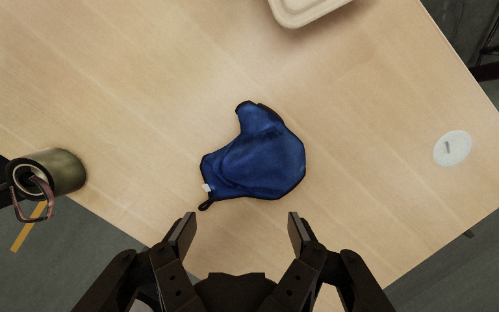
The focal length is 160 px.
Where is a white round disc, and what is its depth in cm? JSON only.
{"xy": [462, 143], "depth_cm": 31.2}
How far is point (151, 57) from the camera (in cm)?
27.3
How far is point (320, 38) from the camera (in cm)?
26.6
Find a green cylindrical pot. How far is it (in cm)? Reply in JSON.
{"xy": [45, 176], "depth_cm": 27.4}
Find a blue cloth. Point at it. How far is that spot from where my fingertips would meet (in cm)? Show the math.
Where the fingertips would meet: pixel (242, 216), depth ≈ 15.4 cm
Blue cloth: pixel (266, 156), depth ≈ 23.3 cm
Forward = object depth - fingertip depth = 23.3 - 15.4 = 7.9 cm
Right of the fingertips ≈ 3.1 cm
Down from the fingertips ≈ -5.8 cm
Total distance = √(forward² + right² + down²) = √(7.9² + 3.1² + (-5.8)²) = 10.3 cm
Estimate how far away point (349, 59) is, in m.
0.274
